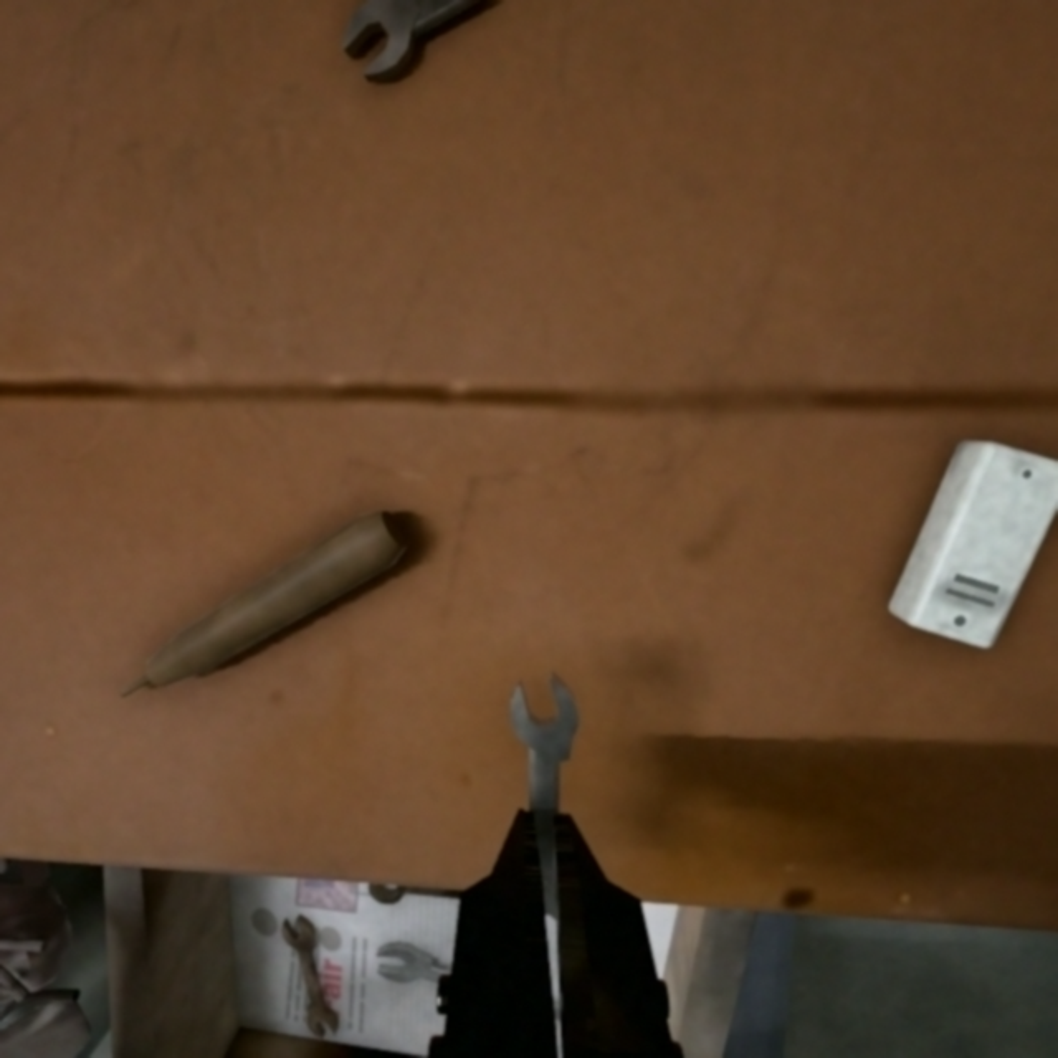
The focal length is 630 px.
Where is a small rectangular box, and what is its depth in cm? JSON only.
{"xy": [959, 582], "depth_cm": 15.3}
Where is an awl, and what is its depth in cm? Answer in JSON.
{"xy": [309, 574], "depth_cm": 16.3}
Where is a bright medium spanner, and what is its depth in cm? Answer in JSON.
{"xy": [425, 971], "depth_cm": 35.0}
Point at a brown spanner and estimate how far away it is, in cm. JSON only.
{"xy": [318, 1004], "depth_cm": 36.3}
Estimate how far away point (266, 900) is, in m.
0.353
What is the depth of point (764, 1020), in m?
0.754
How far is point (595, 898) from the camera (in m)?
0.105
